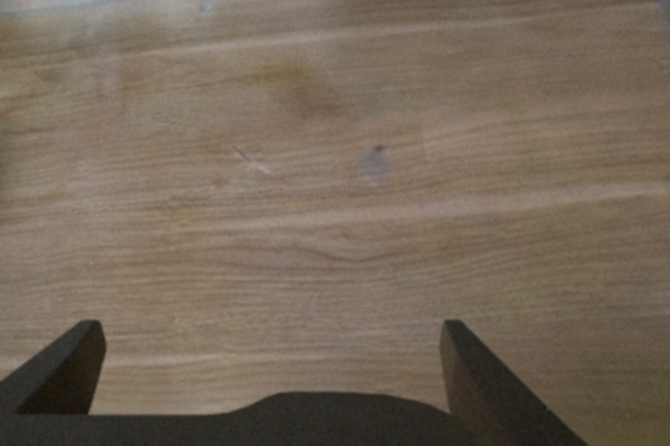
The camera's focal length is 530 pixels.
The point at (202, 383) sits twenty-nine centimetres from the gripper's fingertips.
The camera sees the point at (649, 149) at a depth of forty-two centimetres.
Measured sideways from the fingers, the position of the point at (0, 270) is twenty-six centimetres to the left.
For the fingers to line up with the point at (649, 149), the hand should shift twenty-seven centimetres to the right.
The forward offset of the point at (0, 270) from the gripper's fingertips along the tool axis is twenty-six centimetres.
